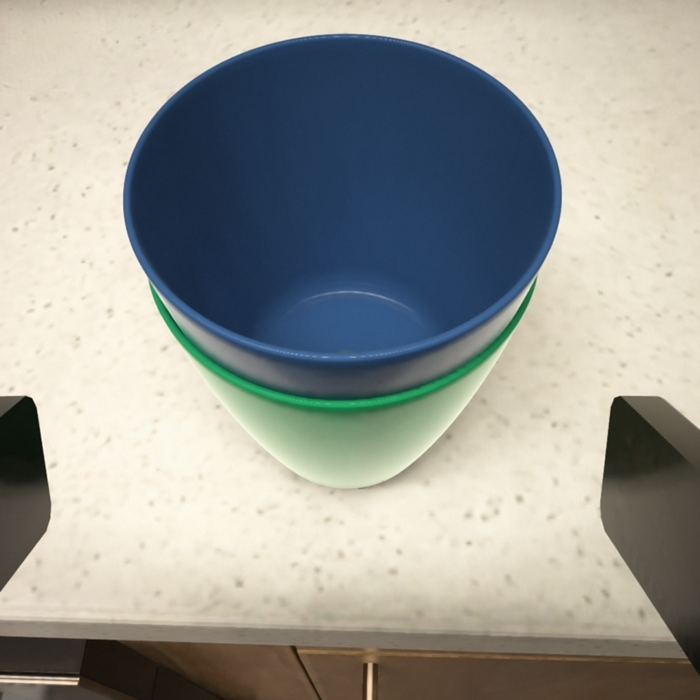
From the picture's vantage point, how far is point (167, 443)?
0.205m

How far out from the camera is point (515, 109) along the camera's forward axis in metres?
0.136

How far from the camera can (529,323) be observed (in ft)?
0.738

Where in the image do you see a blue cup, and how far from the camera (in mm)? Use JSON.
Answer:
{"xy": [339, 199], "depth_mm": 180}

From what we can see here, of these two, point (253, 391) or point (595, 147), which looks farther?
point (595, 147)

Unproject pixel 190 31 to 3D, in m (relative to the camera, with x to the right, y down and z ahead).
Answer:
(-0.067, -0.134, 0.301)

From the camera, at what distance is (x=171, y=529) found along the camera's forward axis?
0.632ft

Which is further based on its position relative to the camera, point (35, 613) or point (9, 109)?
point (9, 109)

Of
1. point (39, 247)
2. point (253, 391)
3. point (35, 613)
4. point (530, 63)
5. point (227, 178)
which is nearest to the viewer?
point (253, 391)

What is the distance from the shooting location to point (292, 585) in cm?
18.5

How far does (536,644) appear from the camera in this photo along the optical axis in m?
0.188

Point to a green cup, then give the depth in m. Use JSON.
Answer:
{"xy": [305, 431], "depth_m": 0.135}

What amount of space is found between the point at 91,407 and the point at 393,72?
0.130 m

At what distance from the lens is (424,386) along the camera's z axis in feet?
0.404

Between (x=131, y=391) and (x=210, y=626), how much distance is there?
0.073 m

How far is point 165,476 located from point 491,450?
0.303 ft

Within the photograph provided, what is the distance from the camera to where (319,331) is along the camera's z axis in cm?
19.3

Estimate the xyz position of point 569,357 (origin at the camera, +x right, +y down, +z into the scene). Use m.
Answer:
(0.067, 0.002, 0.219)
